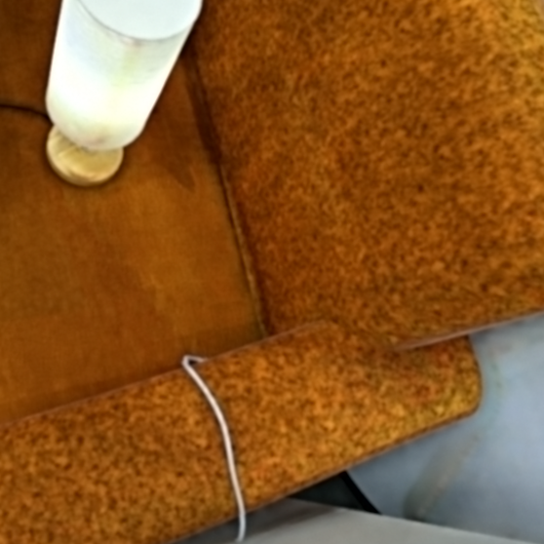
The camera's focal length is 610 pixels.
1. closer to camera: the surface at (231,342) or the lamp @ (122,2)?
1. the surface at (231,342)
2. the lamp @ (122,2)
2
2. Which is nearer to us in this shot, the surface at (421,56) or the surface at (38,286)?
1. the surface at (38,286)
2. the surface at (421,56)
2
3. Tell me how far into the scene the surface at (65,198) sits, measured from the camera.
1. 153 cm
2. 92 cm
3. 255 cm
2
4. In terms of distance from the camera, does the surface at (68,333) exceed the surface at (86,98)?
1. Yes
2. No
1
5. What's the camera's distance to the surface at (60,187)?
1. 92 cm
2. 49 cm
1
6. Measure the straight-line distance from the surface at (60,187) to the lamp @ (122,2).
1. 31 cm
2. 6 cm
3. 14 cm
1
